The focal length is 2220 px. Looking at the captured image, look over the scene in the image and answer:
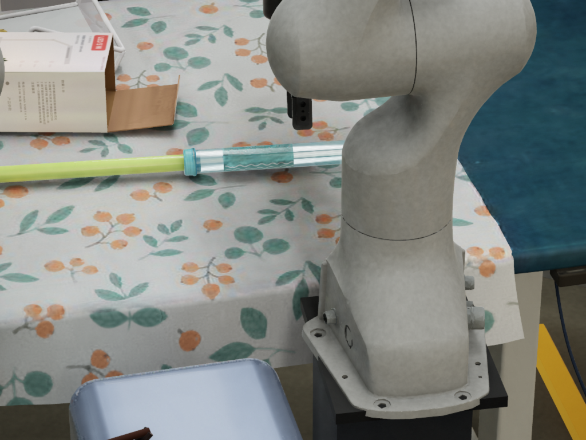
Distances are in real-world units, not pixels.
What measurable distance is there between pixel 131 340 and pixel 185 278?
0.09 meters

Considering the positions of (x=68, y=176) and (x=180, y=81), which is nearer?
(x=68, y=176)

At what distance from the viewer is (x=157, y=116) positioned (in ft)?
8.60

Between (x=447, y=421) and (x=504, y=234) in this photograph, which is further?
(x=504, y=234)

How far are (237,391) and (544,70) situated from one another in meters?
0.80

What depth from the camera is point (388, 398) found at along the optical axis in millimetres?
2145

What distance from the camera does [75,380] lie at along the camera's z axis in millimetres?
2331

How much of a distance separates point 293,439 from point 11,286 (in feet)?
1.39

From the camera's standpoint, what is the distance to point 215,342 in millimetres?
2358

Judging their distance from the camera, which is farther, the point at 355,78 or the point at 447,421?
the point at 447,421

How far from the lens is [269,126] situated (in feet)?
8.62

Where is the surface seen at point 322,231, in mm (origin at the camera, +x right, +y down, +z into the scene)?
(32, 12, 2430)

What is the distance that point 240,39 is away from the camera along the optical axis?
9.243 feet

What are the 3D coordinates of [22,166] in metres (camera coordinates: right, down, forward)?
(-0.306, -0.060, 2.502)

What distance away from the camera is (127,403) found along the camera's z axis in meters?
2.11

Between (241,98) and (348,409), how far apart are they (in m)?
0.65

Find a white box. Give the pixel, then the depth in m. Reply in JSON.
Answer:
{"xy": [83, 100], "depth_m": 2.583}

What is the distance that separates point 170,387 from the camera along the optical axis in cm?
213.5
